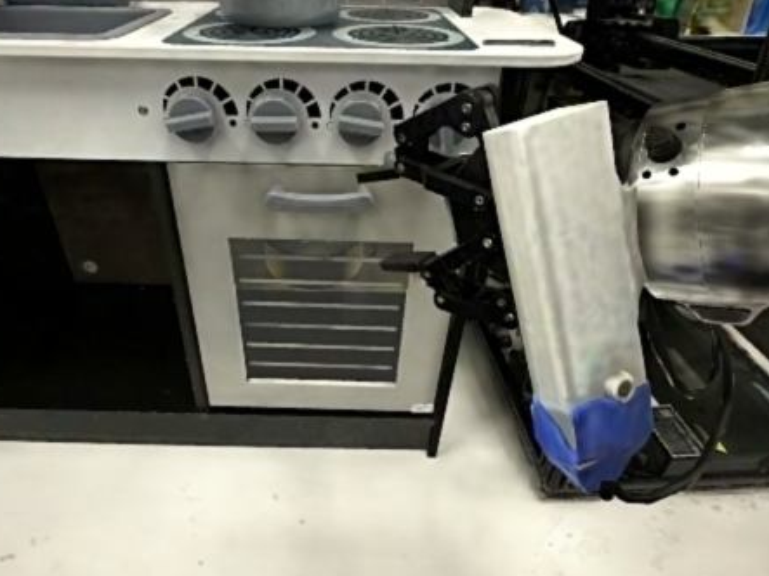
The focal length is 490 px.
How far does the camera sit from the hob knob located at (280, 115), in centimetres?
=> 41.2 centimetres
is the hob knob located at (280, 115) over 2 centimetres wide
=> yep
